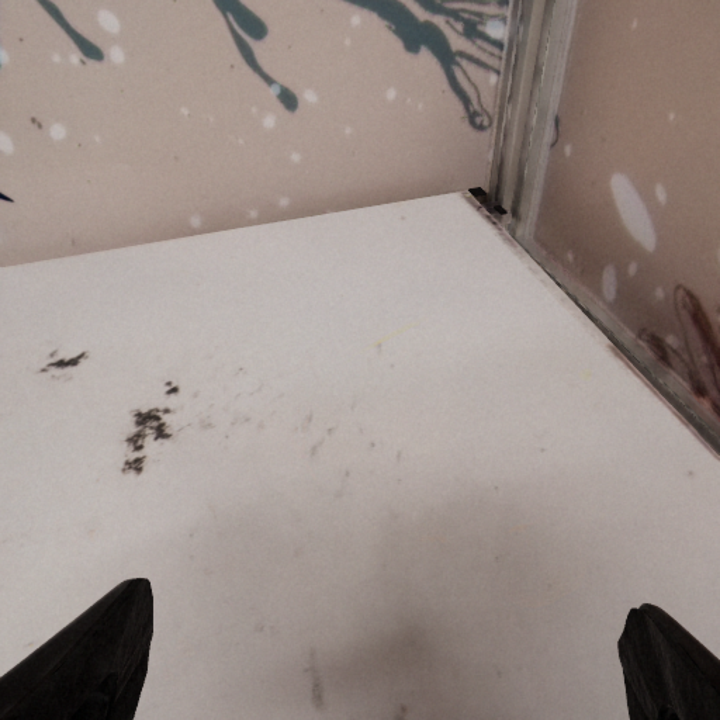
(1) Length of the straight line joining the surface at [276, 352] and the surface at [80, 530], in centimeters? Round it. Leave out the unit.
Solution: 15
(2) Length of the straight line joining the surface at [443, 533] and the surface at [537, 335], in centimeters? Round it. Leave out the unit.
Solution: 16
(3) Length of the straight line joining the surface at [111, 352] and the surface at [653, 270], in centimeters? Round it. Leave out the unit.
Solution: 38
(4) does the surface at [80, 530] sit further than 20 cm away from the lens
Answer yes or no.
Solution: yes
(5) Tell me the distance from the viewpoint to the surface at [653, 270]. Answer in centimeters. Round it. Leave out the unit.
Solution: 38
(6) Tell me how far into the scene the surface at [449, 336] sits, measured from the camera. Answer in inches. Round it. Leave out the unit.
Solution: 14
